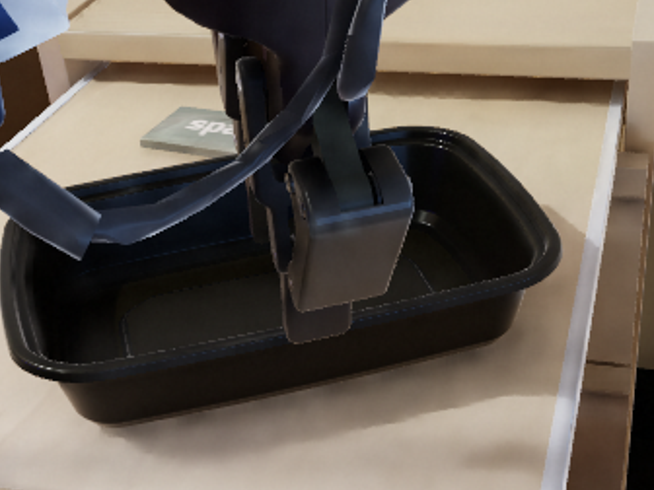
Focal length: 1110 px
Say which is more distant from the camera: the spot at <563, 32> or the spot at <6, 247>.
spot at <563, 32>
Tell me how far into the scene the spot at <368, 253> sits, measured from the camera. In inches, please. Leave out the unit.
11.5
Is it the spot at <649, 251> or the spot at <561, 284> that's farther from the camera?
spot at <649, 251>
